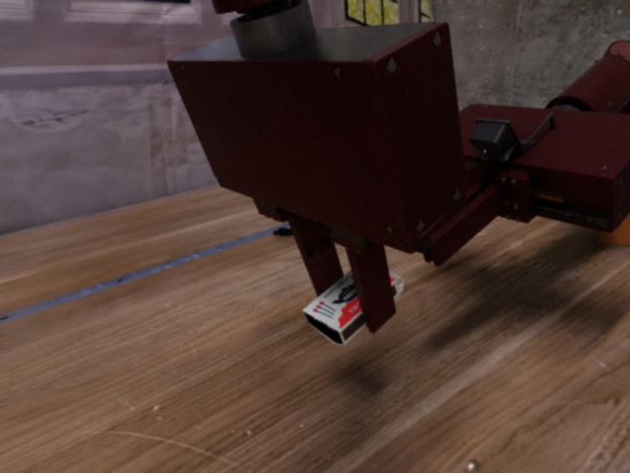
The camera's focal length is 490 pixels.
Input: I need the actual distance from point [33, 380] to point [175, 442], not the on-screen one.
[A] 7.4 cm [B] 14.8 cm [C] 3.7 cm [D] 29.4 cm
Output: B
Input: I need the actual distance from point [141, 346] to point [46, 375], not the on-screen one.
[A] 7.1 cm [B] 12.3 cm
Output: A
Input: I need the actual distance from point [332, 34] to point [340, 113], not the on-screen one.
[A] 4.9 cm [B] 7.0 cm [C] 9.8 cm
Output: A
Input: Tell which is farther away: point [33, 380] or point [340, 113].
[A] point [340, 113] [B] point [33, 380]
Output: B
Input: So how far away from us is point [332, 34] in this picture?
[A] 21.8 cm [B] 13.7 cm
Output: A
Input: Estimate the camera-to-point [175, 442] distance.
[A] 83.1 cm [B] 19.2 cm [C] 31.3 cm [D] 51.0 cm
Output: C
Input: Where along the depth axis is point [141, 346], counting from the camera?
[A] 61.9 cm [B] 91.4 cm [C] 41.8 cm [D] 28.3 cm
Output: C
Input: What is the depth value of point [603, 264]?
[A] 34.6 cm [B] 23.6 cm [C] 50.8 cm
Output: C
